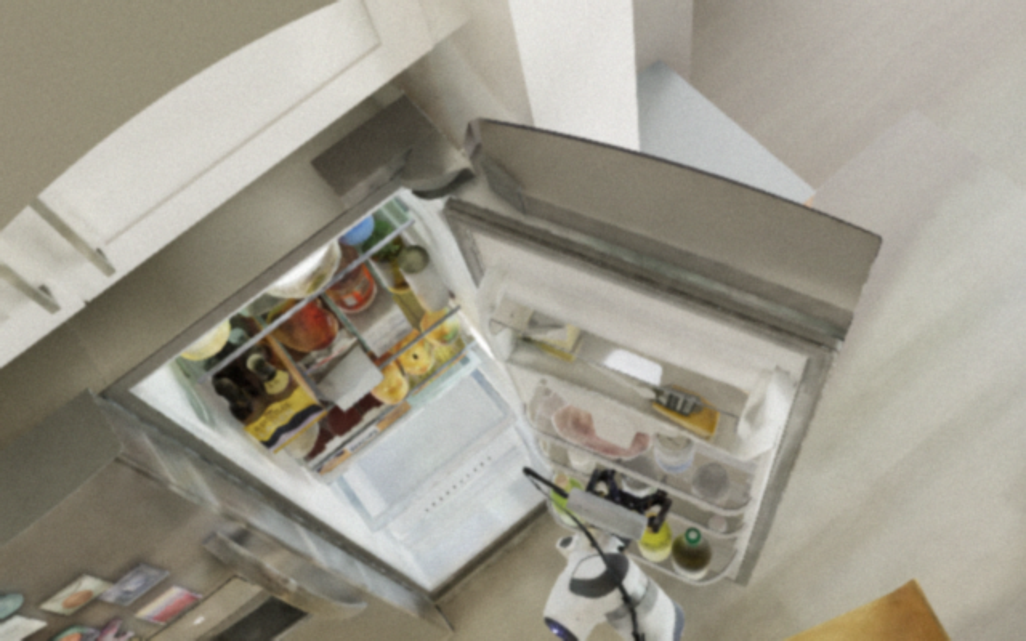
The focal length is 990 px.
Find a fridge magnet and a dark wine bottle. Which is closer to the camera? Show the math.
Fridge magnet: pixel (177, 595), depth ≈ 137.8 cm
Dark wine bottle: pixel (683, 556), depth ≈ 187.0 cm
Depths: 137.8 < 187.0
Closer: fridge magnet
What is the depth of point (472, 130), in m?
1.19
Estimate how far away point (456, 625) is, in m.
2.68
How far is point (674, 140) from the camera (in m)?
2.44
